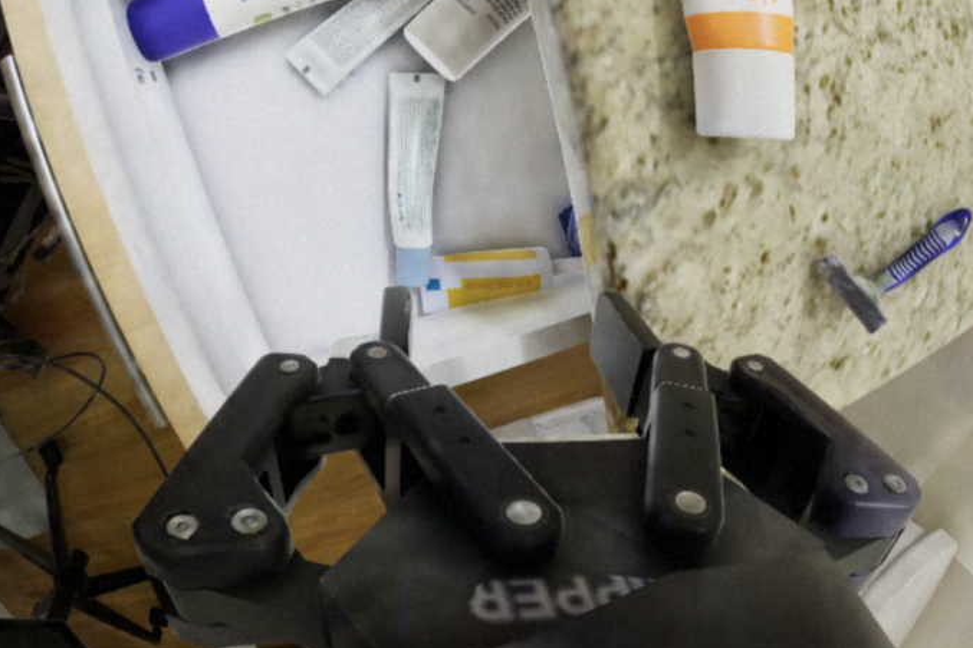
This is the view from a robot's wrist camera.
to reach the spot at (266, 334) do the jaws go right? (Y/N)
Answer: N
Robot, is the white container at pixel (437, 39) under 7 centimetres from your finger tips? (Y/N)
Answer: N
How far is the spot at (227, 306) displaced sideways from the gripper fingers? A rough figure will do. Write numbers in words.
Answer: twelve centimetres left
